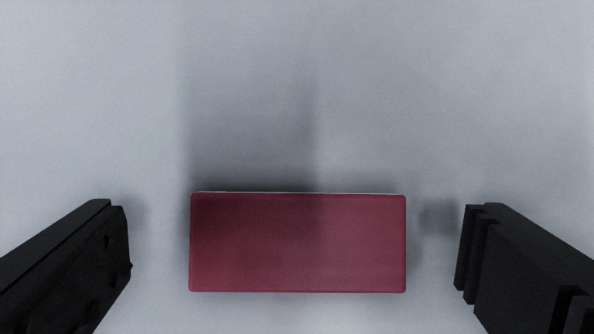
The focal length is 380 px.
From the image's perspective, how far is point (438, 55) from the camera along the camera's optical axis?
0.276ft

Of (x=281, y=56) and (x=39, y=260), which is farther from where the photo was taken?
(x=281, y=56)

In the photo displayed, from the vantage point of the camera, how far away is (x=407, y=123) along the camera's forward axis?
0.083 meters

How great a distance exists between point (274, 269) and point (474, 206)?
0.125 ft

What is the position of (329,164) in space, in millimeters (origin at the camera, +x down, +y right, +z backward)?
(-1, 7, -83)

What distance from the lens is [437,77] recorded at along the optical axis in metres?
0.084

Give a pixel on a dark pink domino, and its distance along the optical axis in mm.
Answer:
[229,237], 74 mm

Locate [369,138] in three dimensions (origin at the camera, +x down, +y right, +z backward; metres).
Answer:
(-0.006, 0.016, -0.083)

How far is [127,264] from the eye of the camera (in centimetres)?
6.6

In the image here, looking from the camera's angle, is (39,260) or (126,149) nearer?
(39,260)

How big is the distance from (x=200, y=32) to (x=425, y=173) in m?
0.058

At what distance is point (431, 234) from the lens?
8.2 cm

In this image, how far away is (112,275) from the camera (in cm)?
6.2

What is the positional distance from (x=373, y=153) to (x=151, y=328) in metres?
0.060

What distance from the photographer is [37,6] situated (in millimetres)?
83

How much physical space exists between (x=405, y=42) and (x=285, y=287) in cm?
5.8

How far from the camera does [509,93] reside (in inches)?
3.31
